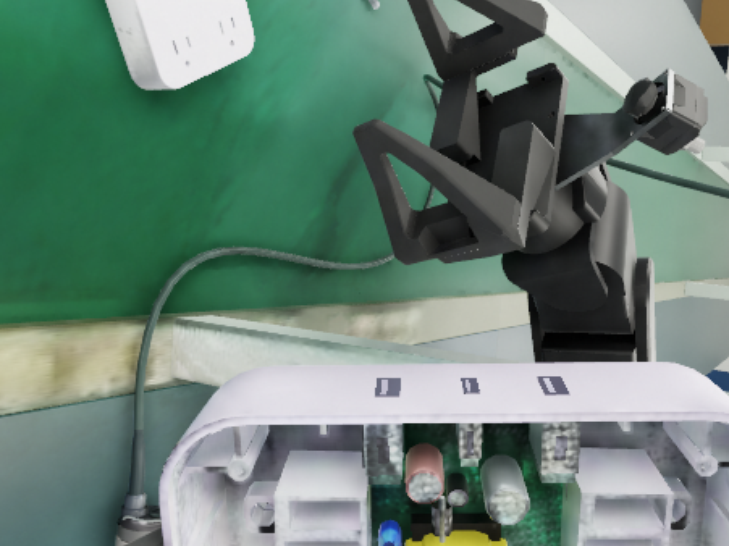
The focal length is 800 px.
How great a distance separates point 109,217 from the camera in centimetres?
49.6

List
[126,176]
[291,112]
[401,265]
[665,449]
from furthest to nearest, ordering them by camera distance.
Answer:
[401,265], [291,112], [126,176], [665,449]

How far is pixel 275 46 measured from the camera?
0.615m

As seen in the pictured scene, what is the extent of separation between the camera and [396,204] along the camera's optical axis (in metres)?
0.375

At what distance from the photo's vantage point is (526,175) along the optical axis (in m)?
0.376

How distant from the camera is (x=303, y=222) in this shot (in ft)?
2.182

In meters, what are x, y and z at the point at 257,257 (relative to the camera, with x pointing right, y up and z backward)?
(-0.081, 0.011, -0.619)

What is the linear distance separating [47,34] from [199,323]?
18.7cm

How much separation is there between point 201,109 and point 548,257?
10.27 inches

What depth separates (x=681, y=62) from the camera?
1.844 metres

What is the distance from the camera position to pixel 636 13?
144.9 cm

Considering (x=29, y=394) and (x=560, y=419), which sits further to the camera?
(x=29, y=394)

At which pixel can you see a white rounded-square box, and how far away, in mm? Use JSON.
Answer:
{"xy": [186, 15], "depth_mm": 502}

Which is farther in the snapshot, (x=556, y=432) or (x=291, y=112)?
(x=291, y=112)

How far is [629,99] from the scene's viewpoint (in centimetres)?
36.7

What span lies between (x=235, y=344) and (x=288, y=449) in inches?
14.60

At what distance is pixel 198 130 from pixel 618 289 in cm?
29.6

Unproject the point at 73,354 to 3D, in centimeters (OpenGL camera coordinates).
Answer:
(-16.6, -4.7, -46.6)
